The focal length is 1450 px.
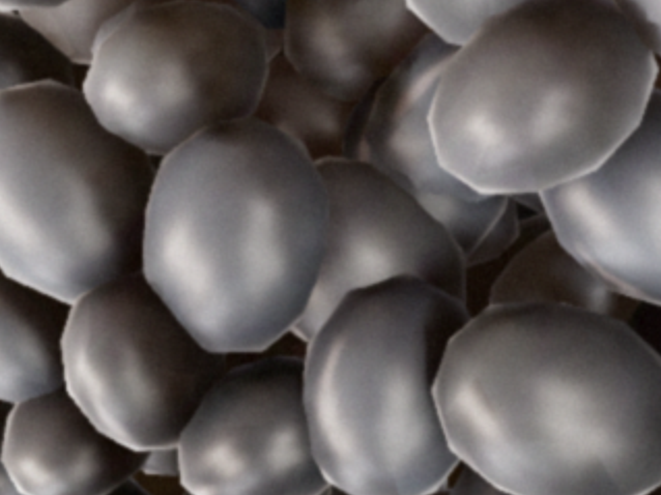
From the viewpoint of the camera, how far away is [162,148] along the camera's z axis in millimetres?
65

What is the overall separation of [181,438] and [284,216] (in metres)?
0.012

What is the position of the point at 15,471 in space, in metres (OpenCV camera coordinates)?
(-0.016, 0.011, 0.071)

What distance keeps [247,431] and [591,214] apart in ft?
0.057

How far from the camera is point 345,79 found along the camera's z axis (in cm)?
6.8

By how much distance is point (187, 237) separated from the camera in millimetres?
63

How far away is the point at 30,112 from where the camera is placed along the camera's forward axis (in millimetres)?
63

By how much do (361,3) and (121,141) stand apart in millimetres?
13

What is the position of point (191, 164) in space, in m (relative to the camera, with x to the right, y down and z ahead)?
(-0.006, -0.004, 0.063)

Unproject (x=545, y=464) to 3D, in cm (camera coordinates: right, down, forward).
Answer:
(0.9, 0.9, 6.0)

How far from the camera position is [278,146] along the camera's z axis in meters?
0.063

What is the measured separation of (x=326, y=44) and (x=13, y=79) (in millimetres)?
16

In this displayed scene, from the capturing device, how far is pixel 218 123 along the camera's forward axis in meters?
0.064

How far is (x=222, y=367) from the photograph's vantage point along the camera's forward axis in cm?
6.8

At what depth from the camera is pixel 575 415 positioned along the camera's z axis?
2.34 inches

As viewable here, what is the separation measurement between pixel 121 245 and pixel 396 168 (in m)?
0.013

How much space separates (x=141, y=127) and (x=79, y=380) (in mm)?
12

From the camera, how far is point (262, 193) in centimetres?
6.2
